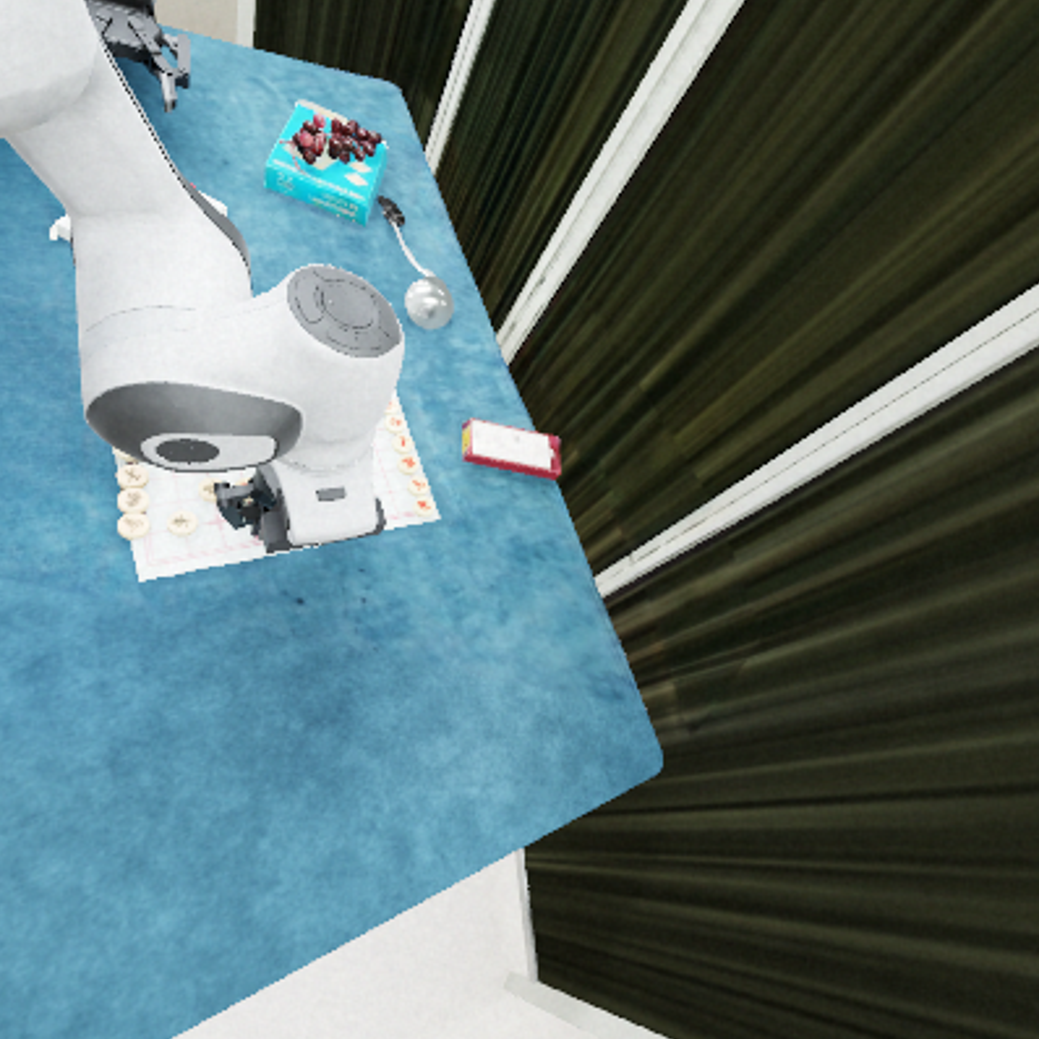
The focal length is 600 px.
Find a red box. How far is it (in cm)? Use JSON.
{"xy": [497, 439], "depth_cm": 79.9}
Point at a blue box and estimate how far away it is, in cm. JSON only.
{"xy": [351, 194], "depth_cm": 85.8}
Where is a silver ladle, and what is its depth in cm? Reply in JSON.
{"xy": [426, 311], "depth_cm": 83.6}
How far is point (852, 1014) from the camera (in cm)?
57.7
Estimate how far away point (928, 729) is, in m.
0.534
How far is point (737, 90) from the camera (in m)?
0.597
